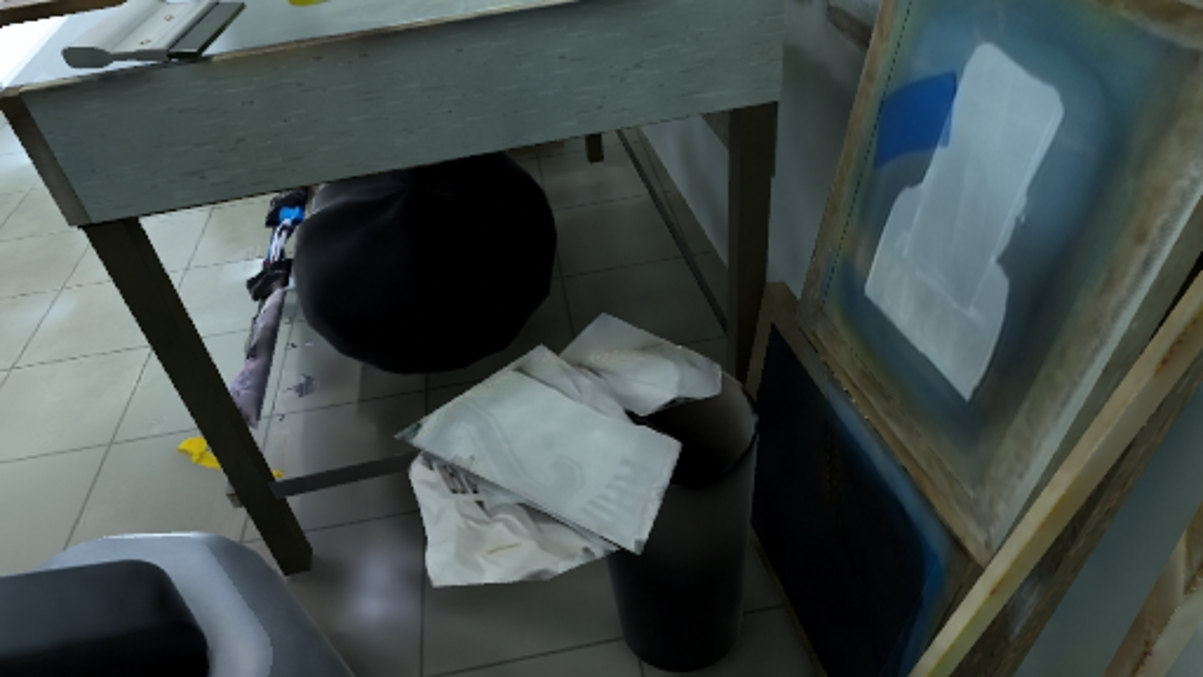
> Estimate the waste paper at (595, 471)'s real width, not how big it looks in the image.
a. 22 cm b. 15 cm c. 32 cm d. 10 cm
b. 15 cm
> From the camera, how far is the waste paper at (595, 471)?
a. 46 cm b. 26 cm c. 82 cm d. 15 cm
c. 82 cm
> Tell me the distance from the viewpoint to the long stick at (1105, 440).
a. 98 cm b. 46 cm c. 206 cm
b. 46 cm
